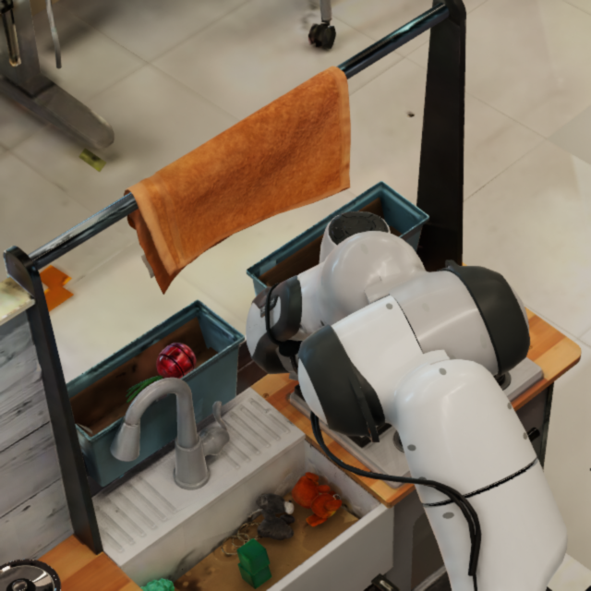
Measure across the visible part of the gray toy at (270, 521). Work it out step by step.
Physical span ≈ 6.1 cm
Edges: (268, 537), (276, 494)
Span in the image = √((276 - 268)² + (537 - 494)²) = 44 px
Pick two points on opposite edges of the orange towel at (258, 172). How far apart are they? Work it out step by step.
Physical span ≈ 30.6 cm
Edges: (139, 241), (350, 121)
Span in the image = √((350 - 139)² + (241 - 121)²) = 243 px
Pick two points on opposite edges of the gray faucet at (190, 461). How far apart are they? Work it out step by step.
Physical span ≈ 9.0 cm
Edges: (178, 486), (208, 427)
Span in the image = √((208 - 178)² + (486 - 427)²) = 66 px
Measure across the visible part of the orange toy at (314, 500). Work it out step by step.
Physical span ≈ 6.6 cm
Edges: (297, 483), (330, 516)
Span in the image = √((330 - 297)² + (516 - 483)²) = 47 px
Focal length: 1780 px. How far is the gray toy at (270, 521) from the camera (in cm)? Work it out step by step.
Depth = focal length · physical span / span in the image = 1780 · 6.1 / 44 = 246.8 cm
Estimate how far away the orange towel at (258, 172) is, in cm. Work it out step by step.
Depth = focal length · physical span / span in the image = 1780 · 30.6 / 243 = 224.1 cm
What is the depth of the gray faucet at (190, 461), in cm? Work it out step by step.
Depth = focal length · physical span / span in the image = 1780 · 9.0 / 66 = 242.7 cm
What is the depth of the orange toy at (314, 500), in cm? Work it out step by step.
Depth = focal length · physical span / span in the image = 1780 · 6.6 / 47 = 250.0 cm
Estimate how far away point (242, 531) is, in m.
2.471
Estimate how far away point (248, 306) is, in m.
3.417
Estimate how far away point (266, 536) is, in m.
2.433
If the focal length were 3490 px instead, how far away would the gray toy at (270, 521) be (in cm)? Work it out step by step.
Depth = focal length · physical span / span in the image = 3490 · 6.1 / 44 = 483.8 cm
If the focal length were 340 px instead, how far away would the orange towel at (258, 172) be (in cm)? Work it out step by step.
Depth = focal length · physical span / span in the image = 340 · 30.6 / 243 = 42.8 cm
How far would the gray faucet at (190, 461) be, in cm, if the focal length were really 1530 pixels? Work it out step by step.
Depth = focal length · physical span / span in the image = 1530 · 9.0 / 66 = 208.6 cm
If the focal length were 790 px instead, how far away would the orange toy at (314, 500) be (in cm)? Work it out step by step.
Depth = focal length · physical span / span in the image = 790 · 6.6 / 47 = 110.9 cm
